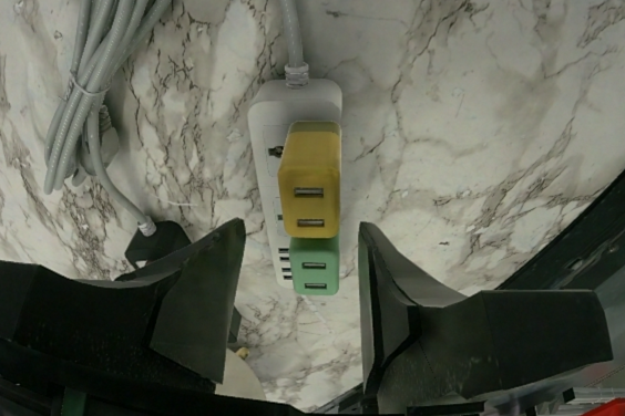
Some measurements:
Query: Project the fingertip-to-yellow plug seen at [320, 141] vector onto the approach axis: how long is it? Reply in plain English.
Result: 3.5 cm more.
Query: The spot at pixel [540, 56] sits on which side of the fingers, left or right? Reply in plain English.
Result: Hmm, right.
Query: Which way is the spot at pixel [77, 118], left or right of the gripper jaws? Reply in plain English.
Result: My answer: left.
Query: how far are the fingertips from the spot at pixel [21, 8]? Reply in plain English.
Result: My estimate: 24.2 cm.
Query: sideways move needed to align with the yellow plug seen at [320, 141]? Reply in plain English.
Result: 0.6 cm to the right.
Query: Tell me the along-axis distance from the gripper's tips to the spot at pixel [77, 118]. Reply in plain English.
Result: Something like 5.0 cm.
